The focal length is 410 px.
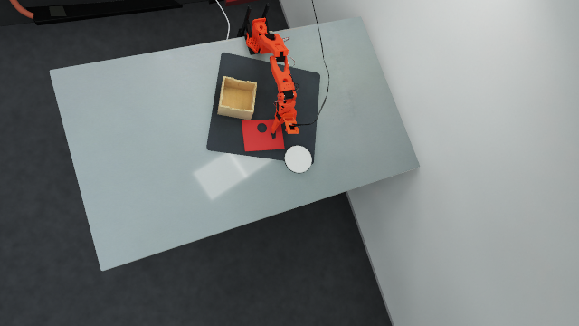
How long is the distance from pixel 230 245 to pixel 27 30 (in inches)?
60.59

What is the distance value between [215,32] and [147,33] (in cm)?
38.5

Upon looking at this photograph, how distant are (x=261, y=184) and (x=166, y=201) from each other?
13.29 inches

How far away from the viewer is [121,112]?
1.420m

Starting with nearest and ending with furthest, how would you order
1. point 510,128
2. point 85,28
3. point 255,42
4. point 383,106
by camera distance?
point 510,128, point 255,42, point 383,106, point 85,28

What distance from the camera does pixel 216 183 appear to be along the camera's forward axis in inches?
56.99

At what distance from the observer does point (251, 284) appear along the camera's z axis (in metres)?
2.123

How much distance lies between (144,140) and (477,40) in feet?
3.721

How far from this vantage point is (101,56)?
2.204 m

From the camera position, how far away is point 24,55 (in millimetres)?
2101

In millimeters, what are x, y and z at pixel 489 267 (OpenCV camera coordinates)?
(718, 374, 1469)

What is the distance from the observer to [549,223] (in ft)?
3.928

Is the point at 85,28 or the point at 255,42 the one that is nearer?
the point at 255,42

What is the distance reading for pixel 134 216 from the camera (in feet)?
4.427

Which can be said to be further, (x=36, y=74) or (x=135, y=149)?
(x=36, y=74)

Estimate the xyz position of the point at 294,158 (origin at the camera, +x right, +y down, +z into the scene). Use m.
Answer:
(0.019, -0.019, 1.538)

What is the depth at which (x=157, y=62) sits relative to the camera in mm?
1497
